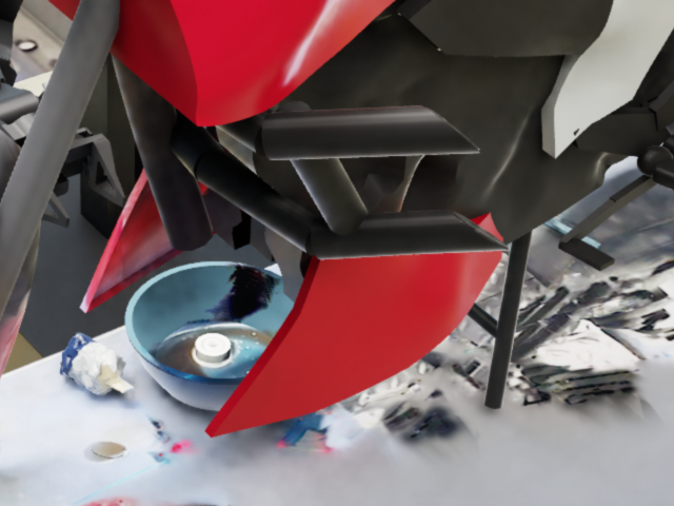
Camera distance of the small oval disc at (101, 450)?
About 2.37 metres
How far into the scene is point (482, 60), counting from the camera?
About 2.08 metres
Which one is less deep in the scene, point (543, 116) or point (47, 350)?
Point (543, 116)
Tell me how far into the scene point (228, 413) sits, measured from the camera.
About 2.09 metres
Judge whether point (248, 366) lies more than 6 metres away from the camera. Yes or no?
No
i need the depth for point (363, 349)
About 2.13 metres
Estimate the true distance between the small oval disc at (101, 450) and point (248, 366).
About 0.22 metres
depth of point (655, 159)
About 2.25 metres
